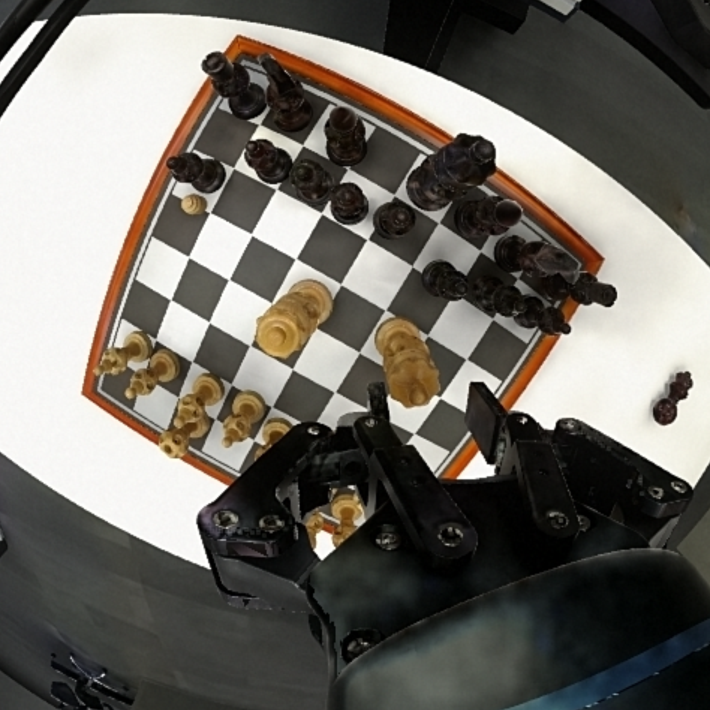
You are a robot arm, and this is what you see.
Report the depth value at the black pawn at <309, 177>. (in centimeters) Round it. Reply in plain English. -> I'd say 20cm.
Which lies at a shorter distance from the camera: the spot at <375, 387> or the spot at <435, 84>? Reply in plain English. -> The spot at <375, 387> sits closer.
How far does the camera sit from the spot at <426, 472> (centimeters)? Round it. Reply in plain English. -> About 9cm from the camera.
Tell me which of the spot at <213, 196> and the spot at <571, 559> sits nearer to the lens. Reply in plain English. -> The spot at <571, 559> is closer.
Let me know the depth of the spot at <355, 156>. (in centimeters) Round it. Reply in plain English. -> About 23cm.
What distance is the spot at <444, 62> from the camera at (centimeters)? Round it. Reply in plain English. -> 81cm, roughly.
